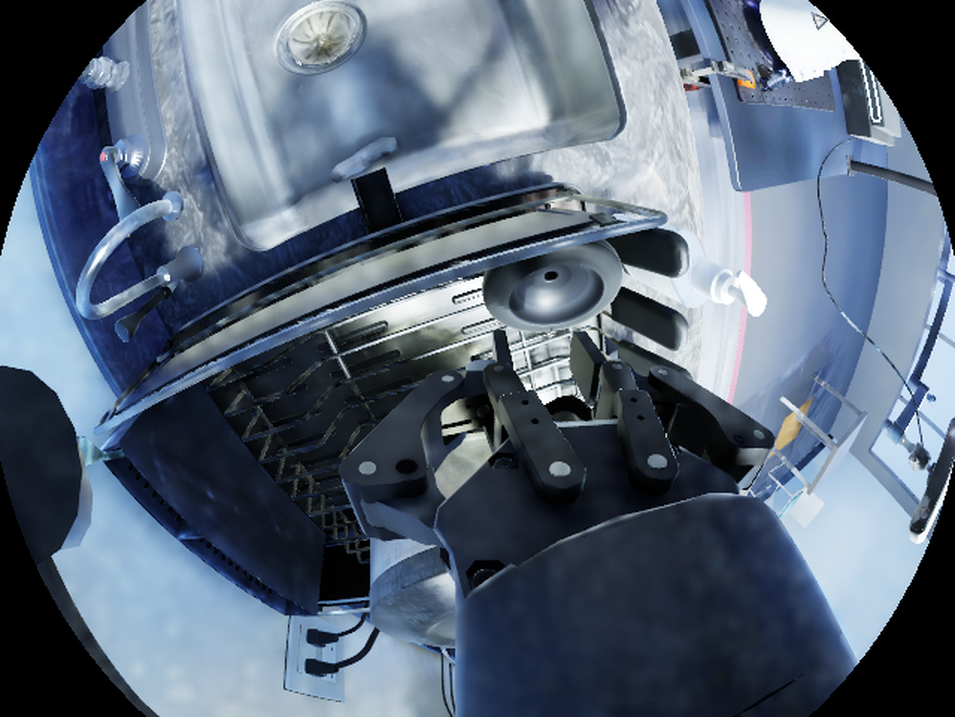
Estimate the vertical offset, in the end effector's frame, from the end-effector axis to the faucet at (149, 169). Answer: Nudge it 15.0 centimeters up.
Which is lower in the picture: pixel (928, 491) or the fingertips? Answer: In the picture, pixel (928, 491) appears lower than the fingertips.
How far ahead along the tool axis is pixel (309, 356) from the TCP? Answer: 10.4 centimeters ahead.
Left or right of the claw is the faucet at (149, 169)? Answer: For the faucet at (149, 169), it's left.
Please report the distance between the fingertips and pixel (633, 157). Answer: Pixel (633, 157) is 24.5 centimeters away.
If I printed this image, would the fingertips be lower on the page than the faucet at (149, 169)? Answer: Yes.
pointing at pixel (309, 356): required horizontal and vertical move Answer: I'd say 18.5 centimeters to the left and 5.7 centimeters down.
